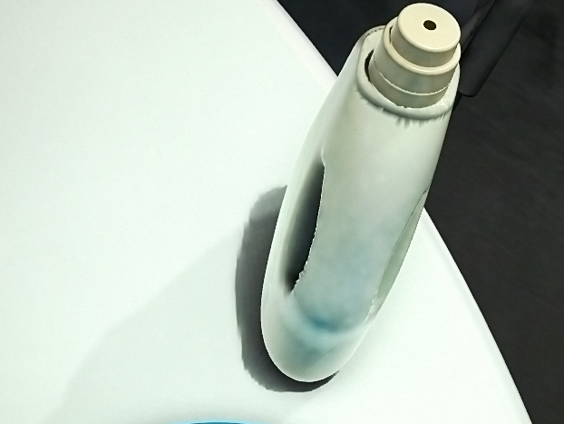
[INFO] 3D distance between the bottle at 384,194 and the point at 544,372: 1.36m
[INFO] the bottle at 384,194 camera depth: 0.24m
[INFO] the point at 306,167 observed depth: 0.26m
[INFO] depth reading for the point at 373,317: 0.27m
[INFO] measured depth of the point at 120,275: 0.29m
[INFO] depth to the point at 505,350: 1.55m
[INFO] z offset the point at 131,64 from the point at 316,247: 0.09m
